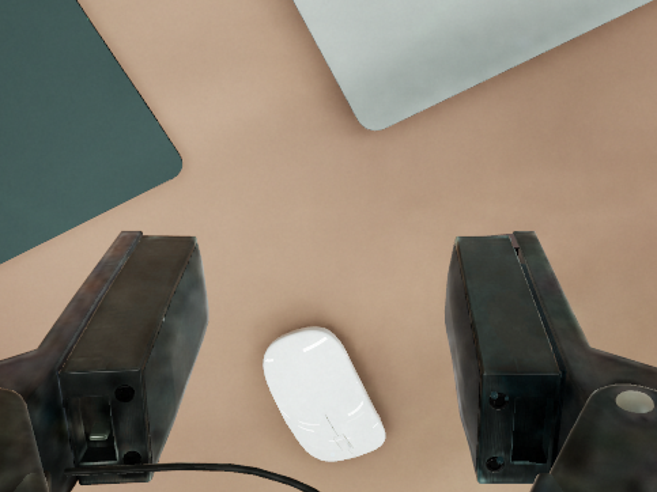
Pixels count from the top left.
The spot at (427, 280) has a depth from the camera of 50.0 centimetres.
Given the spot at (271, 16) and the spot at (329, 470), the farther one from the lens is the spot at (329, 470).
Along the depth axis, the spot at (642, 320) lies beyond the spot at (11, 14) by 7.7 centimetres.
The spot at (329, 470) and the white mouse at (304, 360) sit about 11.8 centimetres from each other.
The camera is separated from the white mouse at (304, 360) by 50.7 centimetres.
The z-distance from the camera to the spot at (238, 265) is 50.1 centimetres.
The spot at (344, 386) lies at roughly 51.1 centimetres from the camera.
